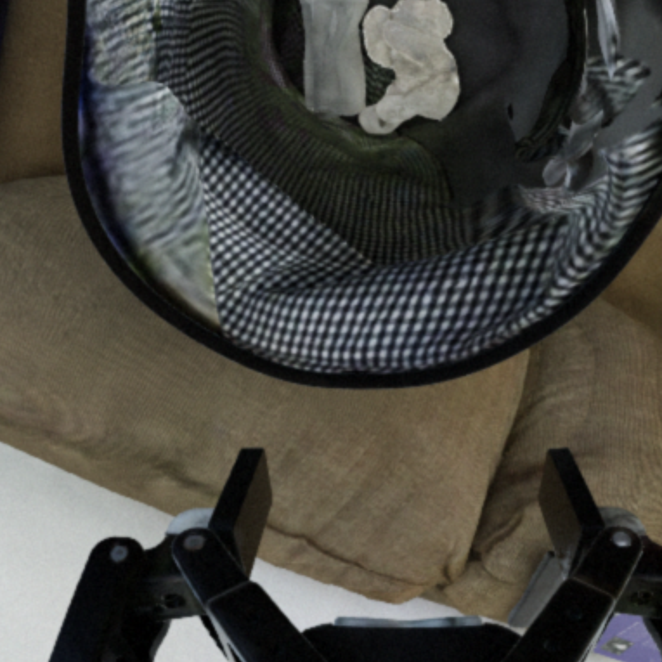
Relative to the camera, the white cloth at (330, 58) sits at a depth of 521mm.
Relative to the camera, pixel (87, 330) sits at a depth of 415mm.
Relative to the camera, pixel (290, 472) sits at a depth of 432mm.
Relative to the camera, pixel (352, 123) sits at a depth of 605mm.
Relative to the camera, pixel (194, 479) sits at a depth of 446mm.
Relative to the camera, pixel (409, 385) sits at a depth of 287mm.
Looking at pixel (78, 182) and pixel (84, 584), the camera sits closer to pixel (84, 584).
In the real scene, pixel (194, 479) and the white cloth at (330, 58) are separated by 468mm, point to point.
